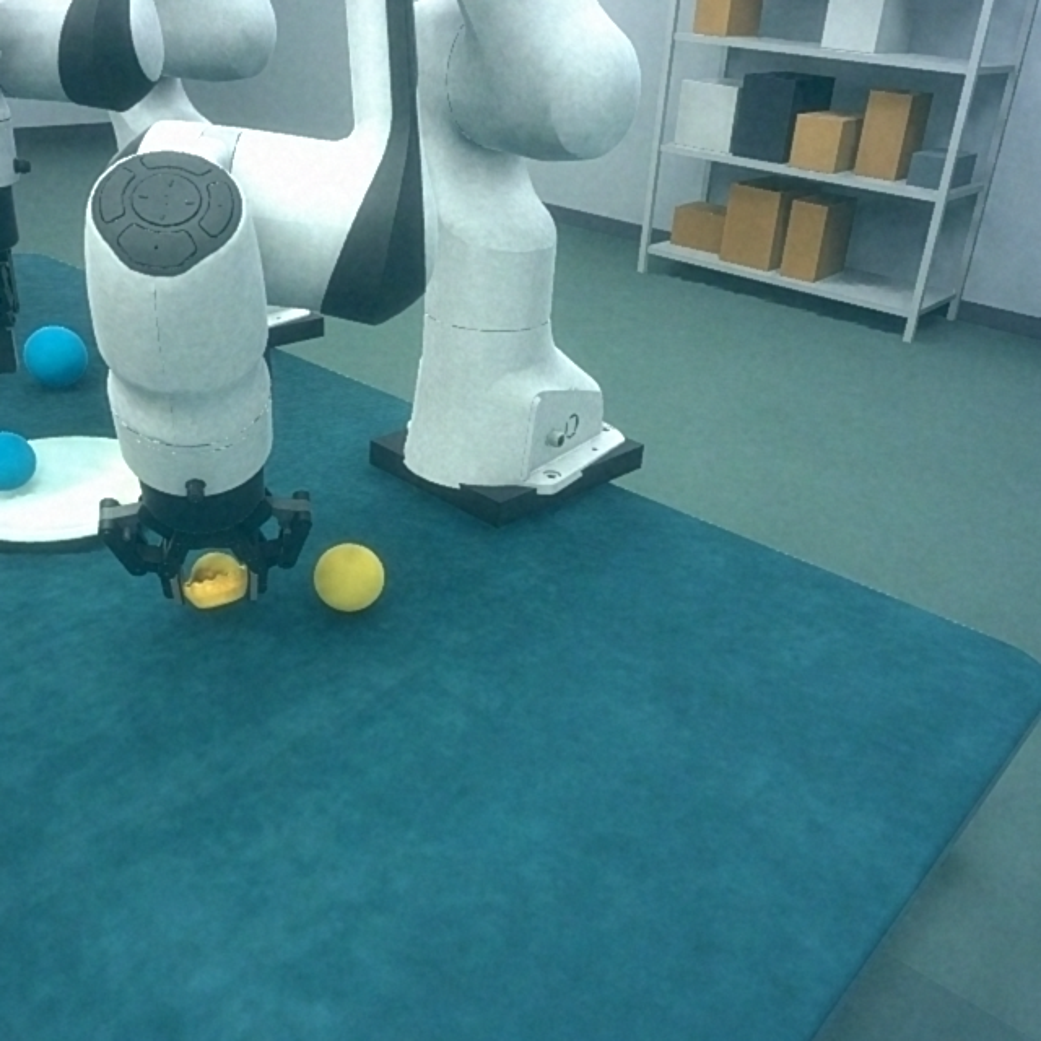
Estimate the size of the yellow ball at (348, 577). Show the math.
True size ≈ 4.9 cm
Opposite edges: (314, 577), (383, 577)
Apparent size = 383 - 314 = 69 px
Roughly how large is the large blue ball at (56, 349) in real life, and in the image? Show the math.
True size ≈ 6.1 cm
Opposite edges: (56, 327), (56, 386)
Apparent size = 386 - 327 = 59 px
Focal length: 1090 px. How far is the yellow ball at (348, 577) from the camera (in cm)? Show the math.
Depth = focal length · true size / apparent size = 1090 · 4.9 / 69 = 77.4 cm
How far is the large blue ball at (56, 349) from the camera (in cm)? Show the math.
Depth = focal length · true size / apparent size = 1090 · 6.1 / 59 = 112.7 cm
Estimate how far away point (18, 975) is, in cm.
50.8
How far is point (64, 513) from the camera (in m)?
0.905
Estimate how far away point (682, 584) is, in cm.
87.7
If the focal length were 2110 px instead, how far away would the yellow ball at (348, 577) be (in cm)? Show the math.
Depth = focal length · true size / apparent size = 2110 · 4.9 / 69 = 149.8 cm
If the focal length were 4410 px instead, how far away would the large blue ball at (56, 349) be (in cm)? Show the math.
Depth = focal length · true size / apparent size = 4410 · 6.1 / 59 = 455.9 cm
